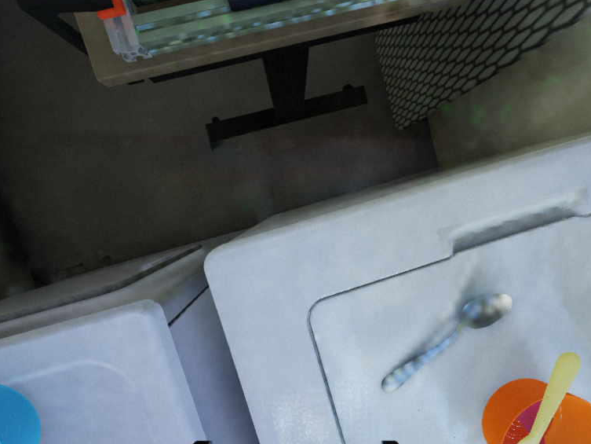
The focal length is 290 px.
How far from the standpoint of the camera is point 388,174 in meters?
1.19

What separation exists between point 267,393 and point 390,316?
15.6cm

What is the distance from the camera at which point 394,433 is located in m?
0.32

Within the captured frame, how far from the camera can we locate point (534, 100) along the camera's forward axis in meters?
0.65

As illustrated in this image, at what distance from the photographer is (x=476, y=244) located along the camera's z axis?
31.5 centimetres

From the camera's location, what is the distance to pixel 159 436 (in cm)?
31.1

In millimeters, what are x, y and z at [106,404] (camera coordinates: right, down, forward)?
(-189, 184, 312)

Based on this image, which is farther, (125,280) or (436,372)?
(125,280)

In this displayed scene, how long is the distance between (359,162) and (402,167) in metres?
0.19

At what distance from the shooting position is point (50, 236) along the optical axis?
1223 mm

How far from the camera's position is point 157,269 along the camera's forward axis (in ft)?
1.89

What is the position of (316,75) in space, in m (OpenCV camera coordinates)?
(0.093, -0.591, 1.167)

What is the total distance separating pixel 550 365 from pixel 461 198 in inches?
8.96

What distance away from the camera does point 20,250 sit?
121.4cm

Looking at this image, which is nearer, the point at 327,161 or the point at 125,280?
the point at 125,280

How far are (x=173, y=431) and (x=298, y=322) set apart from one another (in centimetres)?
17.0

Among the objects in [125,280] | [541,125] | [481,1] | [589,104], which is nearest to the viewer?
[125,280]
